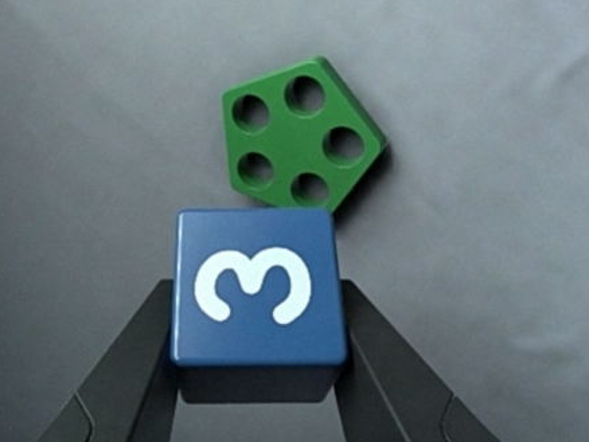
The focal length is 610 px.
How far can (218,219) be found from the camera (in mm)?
112

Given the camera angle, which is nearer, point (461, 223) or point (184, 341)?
point (184, 341)

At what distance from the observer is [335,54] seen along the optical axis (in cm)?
18.3

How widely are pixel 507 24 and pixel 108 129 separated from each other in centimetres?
13.9

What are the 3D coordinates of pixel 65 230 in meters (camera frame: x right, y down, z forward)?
(-0.097, 0.004, 0.250)

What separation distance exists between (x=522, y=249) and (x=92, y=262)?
0.16m

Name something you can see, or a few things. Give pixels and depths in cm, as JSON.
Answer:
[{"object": "blue block", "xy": [281, 327], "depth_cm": 10.4}, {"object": "green pentagon", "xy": [289, 124], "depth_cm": 18.8}]

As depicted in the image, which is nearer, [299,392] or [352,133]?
[299,392]

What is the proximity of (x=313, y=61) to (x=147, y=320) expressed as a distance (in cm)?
10.1

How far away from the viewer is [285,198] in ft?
0.65

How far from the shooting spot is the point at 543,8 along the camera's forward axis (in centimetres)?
16.1

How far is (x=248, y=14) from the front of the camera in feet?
0.61

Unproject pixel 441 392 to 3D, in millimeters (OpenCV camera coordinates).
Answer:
(21, 25, 94)

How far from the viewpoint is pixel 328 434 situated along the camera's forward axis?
248 mm

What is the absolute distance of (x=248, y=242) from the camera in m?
0.11

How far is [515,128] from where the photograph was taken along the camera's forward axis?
0.18 m

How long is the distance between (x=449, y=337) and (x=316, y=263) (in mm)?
116

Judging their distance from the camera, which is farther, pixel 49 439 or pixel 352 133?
pixel 352 133
